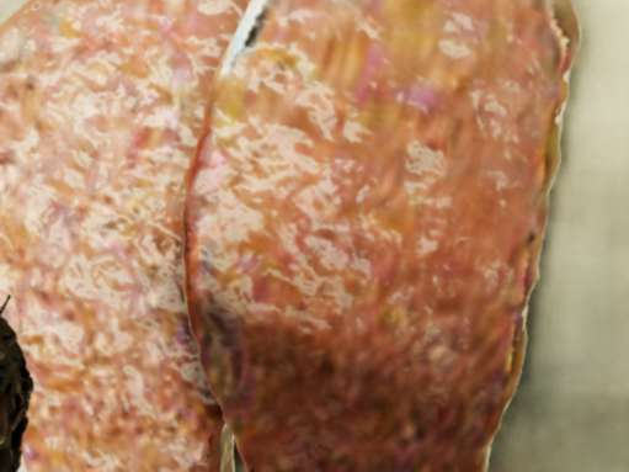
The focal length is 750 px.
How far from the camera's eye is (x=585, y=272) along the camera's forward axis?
0.454ft

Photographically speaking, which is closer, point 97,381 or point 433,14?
point 433,14

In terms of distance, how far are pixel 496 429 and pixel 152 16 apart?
0.096 m

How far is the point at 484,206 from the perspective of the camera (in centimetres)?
12.7

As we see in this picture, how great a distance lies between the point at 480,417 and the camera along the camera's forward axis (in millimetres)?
131

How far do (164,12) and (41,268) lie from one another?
0.053m

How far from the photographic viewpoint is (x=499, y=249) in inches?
5.04

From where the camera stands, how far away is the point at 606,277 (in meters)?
0.138

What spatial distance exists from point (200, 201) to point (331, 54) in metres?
0.032

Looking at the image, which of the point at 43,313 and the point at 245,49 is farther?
the point at 43,313

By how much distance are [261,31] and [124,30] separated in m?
0.031

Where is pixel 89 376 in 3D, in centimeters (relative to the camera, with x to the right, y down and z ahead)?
(-4.3, 2.7, 14.5)

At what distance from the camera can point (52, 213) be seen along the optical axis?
0.143m

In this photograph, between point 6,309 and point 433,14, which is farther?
point 6,309

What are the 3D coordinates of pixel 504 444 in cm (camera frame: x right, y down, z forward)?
(3.6, 4.0, 14.4)

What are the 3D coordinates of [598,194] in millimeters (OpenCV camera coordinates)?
(52, -8, 137)

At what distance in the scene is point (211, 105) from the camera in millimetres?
124

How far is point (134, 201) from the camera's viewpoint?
0.141 metres

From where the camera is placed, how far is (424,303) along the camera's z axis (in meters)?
0.128

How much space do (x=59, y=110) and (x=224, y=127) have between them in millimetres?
37
